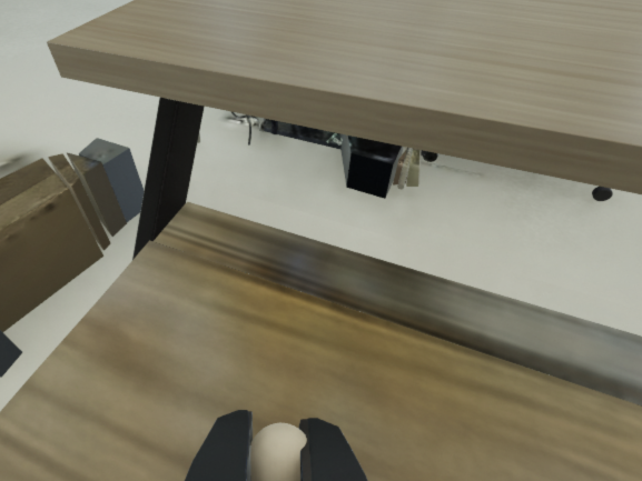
Q: Is point x=473, y=444 less than 4.9 inches from the camera?
A: no
Q: Is point x=432, y=37 less than 20 inches from the camera?
A: yes
Q: Is point x=475, y=129 less than 2.7 inches from the camera?
A: no
Q: Is point x=252, y=468 less than 9 inches from the camera?
A: yes
Q: Is point x=633, y=443 less than 20 inches from the camera?
A: yes
Q: Is point x=569, y=97 less than 4 inches from the camera?
A: no
Q: what is distance of point x=277, y=41 to the camera
A: 6.2 inches
Q: Distance between point x=633, y=443 and point x=569, y=97 please
A: 6.3 inches
